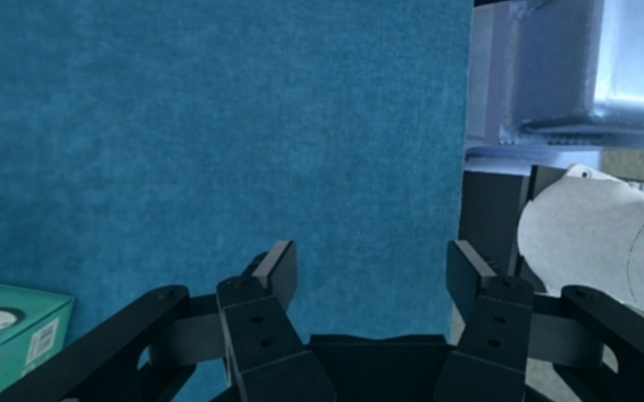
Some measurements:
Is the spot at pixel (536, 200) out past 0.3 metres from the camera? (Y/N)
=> Y
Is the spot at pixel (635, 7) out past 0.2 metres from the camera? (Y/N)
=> Y
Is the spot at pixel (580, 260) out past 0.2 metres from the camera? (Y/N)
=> Y
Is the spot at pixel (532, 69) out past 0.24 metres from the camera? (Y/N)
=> Y
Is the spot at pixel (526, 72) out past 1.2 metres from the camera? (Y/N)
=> N
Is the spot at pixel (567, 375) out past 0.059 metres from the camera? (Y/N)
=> Y
